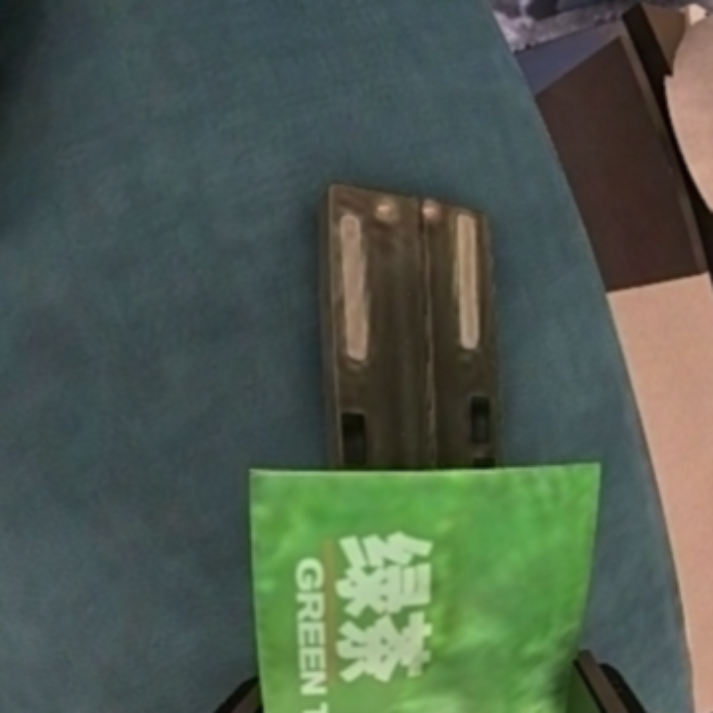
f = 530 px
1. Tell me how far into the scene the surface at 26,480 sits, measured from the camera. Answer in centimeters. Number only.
14.2
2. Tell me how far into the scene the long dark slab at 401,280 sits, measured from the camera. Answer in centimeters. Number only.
16.2
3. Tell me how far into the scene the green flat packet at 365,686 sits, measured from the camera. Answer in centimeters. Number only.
10.5
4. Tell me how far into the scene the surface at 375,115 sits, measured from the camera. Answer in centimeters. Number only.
17.9
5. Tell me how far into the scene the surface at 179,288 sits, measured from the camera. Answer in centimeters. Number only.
15.8
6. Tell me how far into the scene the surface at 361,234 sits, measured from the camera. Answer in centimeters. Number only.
15.9
